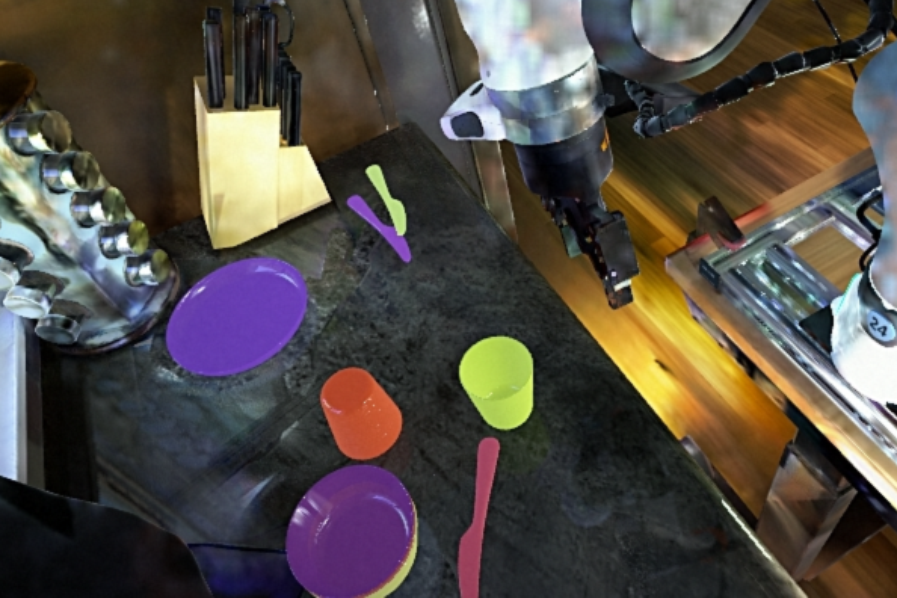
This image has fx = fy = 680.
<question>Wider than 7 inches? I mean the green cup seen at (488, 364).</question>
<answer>nope</answer>
